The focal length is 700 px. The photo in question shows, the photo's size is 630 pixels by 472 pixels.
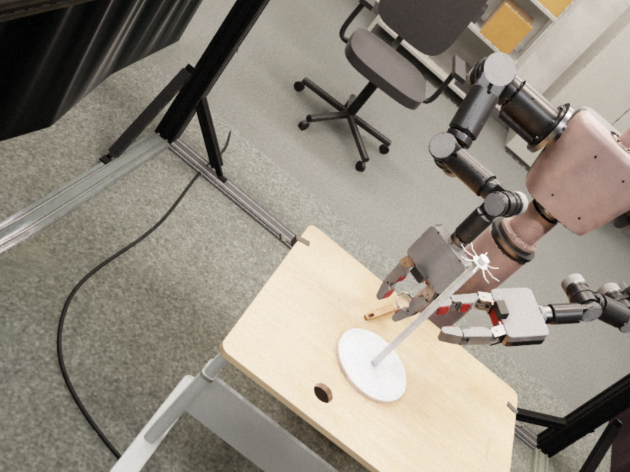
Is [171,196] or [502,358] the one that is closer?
[171,196]

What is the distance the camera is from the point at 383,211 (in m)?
3.55

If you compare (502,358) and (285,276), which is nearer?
(285,276)

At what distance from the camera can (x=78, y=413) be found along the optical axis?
1.89m

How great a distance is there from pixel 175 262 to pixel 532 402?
71.35 inches

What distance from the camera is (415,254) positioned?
174.8cm

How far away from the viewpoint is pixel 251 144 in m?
3.24

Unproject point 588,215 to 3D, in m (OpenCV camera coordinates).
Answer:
(0.759, -0.057, 1.875)

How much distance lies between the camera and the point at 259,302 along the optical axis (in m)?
1.63

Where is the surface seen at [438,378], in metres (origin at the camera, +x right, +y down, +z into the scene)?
(0.332, 0.383, 1.839)

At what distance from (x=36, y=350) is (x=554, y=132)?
1.51m

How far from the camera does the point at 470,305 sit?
165.3cm

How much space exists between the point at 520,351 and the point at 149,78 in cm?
218.5

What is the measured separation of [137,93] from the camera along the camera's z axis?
2.98 m

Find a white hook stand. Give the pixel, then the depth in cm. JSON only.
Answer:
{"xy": [365, 359], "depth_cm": 169.8}

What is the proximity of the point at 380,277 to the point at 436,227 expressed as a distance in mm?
1447

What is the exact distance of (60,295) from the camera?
2.10m

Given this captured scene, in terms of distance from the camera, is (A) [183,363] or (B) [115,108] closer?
(A) [183,363]
